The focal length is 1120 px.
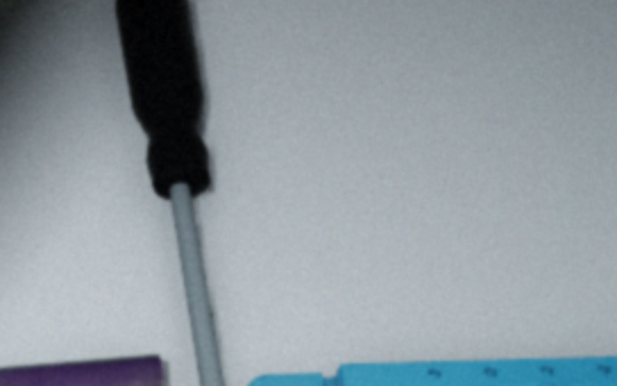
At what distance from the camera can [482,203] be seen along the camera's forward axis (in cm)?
36.1

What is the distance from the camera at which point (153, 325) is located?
0.320m

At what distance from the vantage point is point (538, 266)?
0.346 meters

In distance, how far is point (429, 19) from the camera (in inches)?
16.51

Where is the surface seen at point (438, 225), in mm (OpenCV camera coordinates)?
(40, 10, 353)

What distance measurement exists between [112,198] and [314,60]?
9.4 centimetres

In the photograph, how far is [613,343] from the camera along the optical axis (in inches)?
12.95

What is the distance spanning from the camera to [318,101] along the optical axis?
1.269 ft

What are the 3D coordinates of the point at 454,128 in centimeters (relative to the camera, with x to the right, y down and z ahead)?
(4.8, -2.1, 38.2)

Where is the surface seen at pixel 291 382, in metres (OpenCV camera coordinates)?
(-0.005, 0.052, 0.307)

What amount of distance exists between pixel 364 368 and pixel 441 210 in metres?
0.073

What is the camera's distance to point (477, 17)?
1.384 ft

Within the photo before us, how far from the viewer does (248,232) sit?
0.346 m

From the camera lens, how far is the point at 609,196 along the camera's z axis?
367mm
